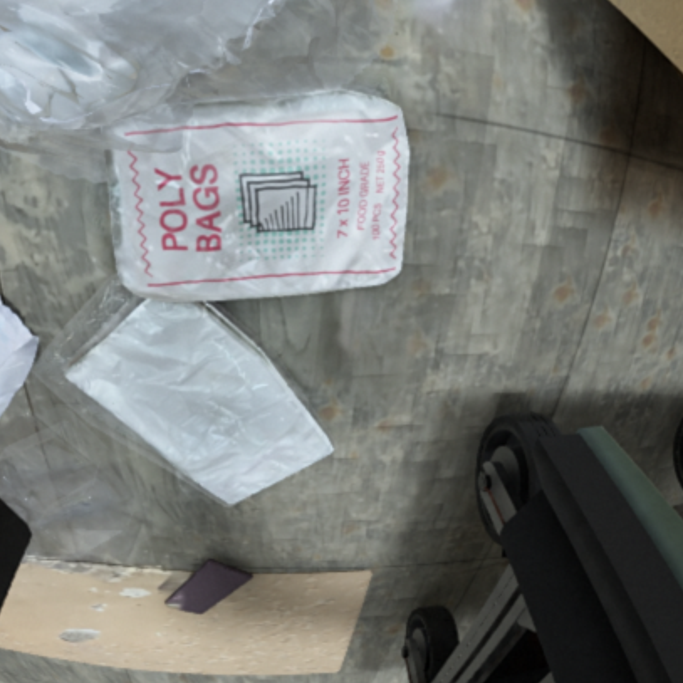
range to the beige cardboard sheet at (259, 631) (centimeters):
74.4
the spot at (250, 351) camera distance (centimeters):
45.9
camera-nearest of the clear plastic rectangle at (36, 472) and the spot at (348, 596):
clear plastic rectangle at (36, 472)
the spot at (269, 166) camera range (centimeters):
36.9
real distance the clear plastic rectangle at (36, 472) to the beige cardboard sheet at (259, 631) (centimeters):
47.1
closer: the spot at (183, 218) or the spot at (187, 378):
spot at (183, 218)
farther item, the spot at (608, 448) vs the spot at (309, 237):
spot at (309, 237)
